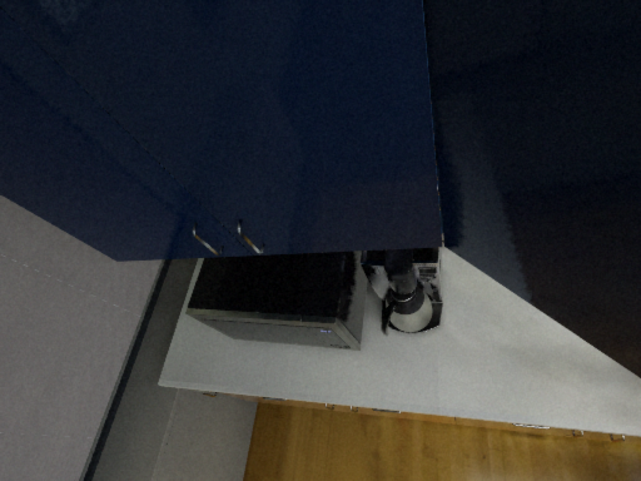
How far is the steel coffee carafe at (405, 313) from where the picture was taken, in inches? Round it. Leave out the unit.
43
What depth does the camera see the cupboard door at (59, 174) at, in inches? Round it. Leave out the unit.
26
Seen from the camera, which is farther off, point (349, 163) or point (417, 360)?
point (417, 360)
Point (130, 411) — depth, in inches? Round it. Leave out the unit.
61
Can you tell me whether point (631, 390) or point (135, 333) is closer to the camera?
point (631, 390)
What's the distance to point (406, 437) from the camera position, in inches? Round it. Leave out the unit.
71
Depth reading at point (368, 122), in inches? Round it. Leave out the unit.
18
